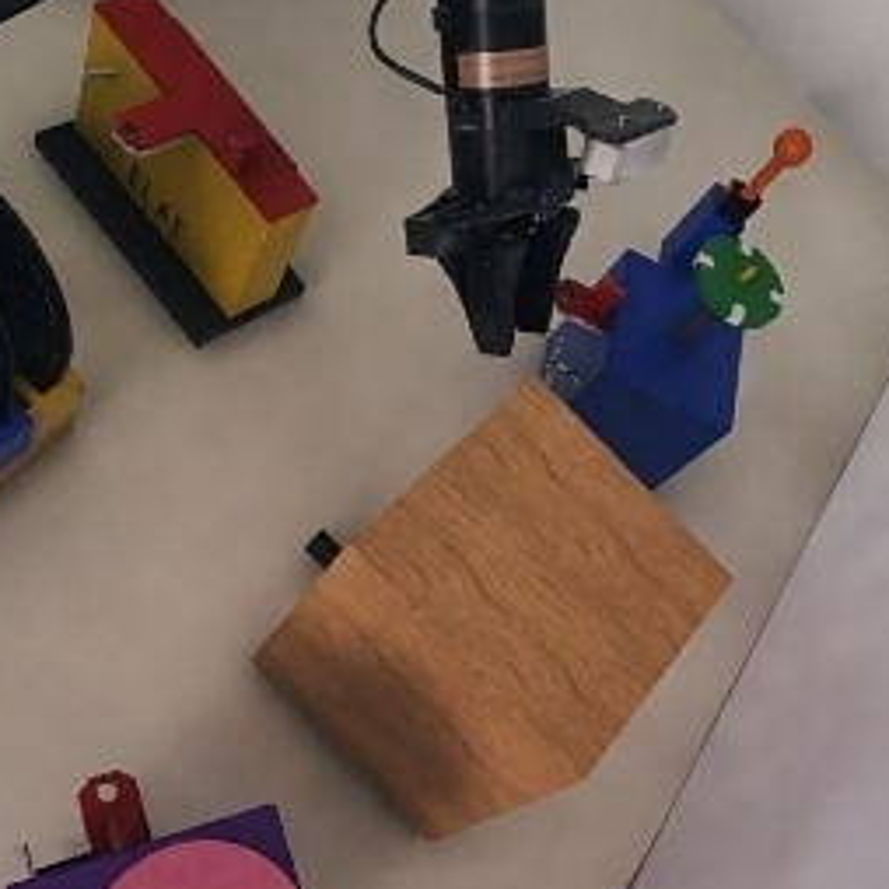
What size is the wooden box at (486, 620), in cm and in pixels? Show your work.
Real size ≈ 23.4 cm
Opposite edges: (346, 758), (636, 476)
Size in the image = sqrt((636 - 346)^2 + (758 - 476)^2) = 405 px
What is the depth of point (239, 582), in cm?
68.0
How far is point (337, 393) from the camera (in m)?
0.761
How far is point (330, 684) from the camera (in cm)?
61.3
